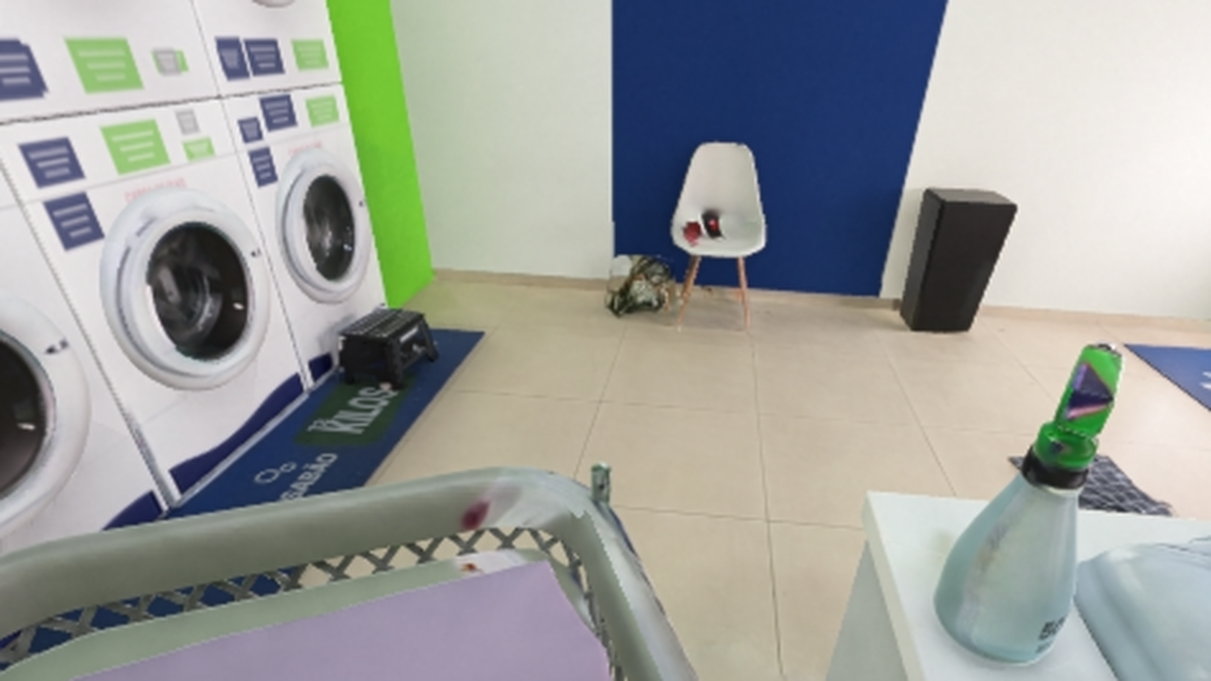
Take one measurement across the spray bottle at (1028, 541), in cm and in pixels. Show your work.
Real span ~ 22.0 cm
Edge pixels: (973, 652), (1123, 354)
Apparent span = sqrt((1123 - 973)**2 + (652 - 354)**2) = 334 px
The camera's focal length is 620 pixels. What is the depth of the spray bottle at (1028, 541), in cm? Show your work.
Depth = focal length * real span / apparent span = 620 * 22.0 / 334 = 40.8 cm
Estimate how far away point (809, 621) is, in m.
1.486
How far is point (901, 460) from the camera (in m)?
2.070
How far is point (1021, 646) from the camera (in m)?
0.420
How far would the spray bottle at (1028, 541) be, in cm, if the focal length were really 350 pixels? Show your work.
Depth = focal length * real span / apparent span = 350 * 22.0 / 334 = 23.1 cm
